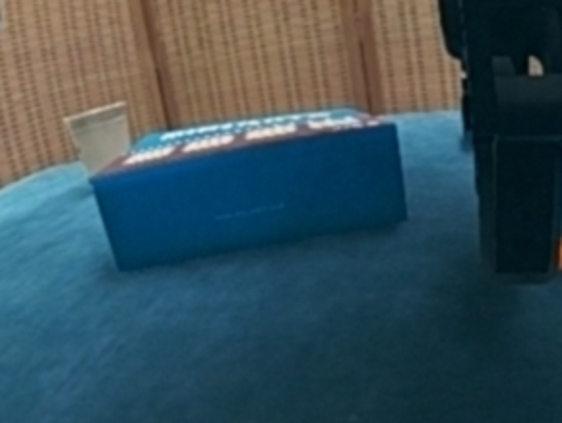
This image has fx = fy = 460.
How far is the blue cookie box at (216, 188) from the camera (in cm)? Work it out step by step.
Actual size ≈ 16.3 cm
Edges: (98, 210), (400, 156)
Apparent size = sqrt((400 - 98)^2 + (210 - 156)^2) = 307 px
Distance = focal length * actual size / apparent size = 460 * 16.3 / 307 = 24.4 cm
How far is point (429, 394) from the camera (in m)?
0.124
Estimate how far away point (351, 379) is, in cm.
13.7
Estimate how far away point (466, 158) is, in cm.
34.9
